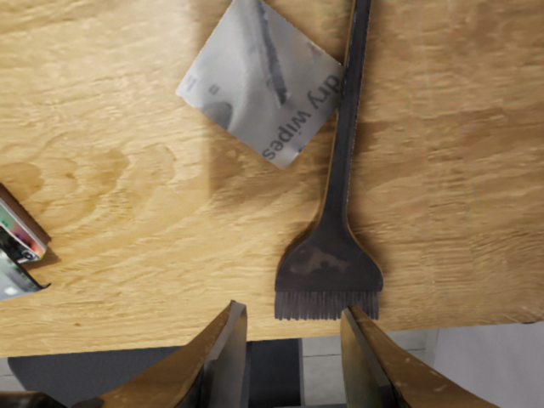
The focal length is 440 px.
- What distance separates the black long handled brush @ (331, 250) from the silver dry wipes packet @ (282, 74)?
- Roughly 8.5 cm.
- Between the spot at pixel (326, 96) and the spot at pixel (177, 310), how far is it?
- Looks like 14.6 cm.
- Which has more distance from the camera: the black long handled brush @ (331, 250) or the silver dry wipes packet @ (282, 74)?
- The black long handled brush, I'd say.
